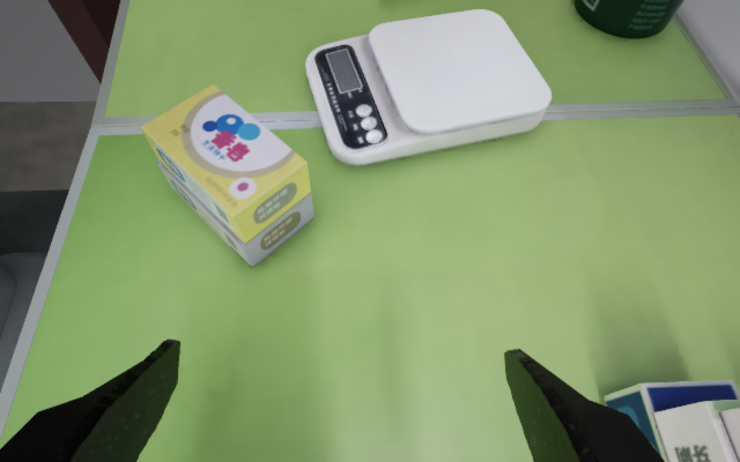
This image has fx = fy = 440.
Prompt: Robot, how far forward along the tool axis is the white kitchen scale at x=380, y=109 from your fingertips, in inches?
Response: ~11 inches

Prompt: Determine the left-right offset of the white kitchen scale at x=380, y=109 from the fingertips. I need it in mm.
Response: 16 millimetres right

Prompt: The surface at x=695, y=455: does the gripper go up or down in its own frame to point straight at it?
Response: down

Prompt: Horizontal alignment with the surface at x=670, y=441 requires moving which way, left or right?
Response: right

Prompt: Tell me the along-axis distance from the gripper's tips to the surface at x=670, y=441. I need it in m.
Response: ~0.07 metres

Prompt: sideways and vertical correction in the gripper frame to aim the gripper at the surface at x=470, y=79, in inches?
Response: 4 inches right / 3 inches up

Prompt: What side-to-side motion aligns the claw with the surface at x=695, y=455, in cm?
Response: 16 centimetres right

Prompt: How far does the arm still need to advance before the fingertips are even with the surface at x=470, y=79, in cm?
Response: ~28 centimetres

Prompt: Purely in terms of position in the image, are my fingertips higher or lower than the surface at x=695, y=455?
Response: higher

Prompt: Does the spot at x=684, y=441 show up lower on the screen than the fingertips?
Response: yes

